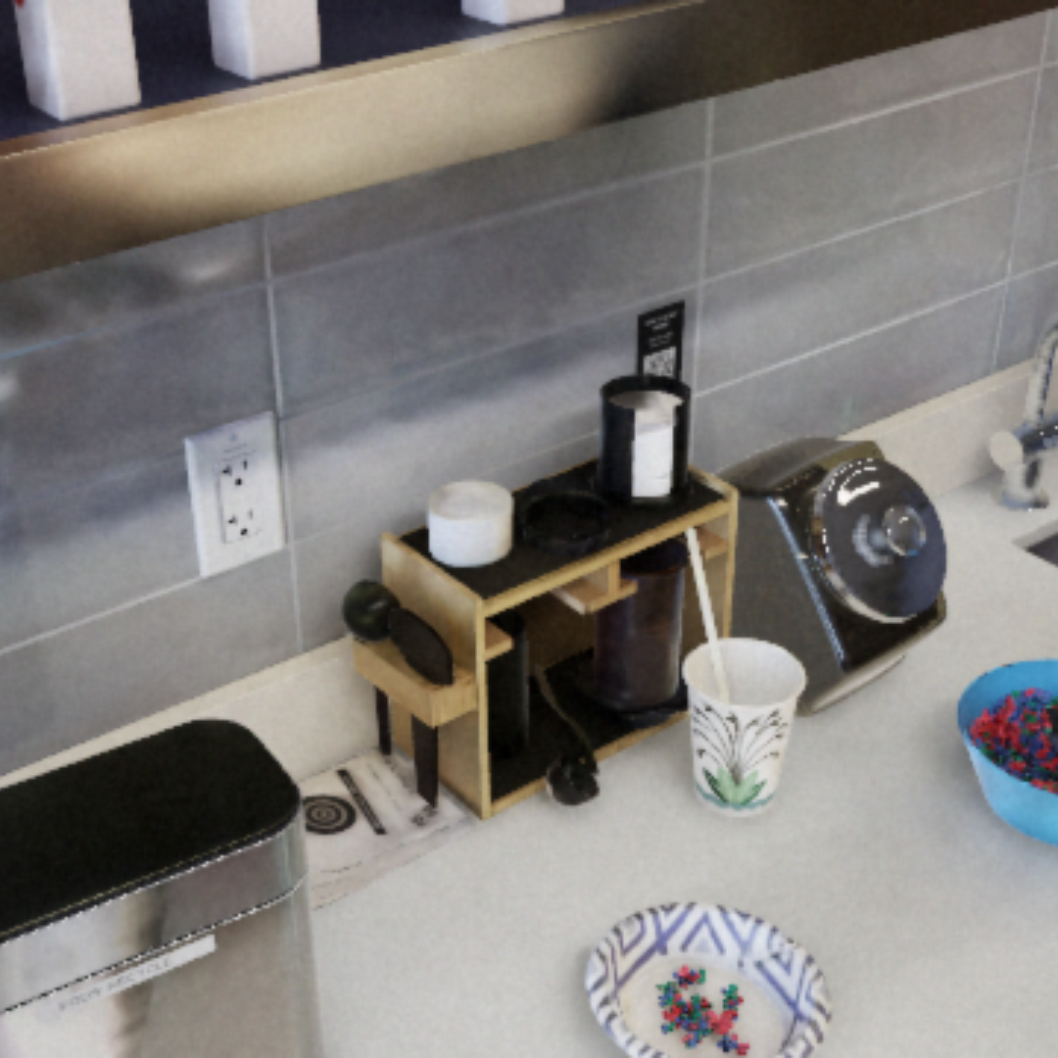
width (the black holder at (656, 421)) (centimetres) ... 6.5
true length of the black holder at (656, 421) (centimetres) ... 10.9
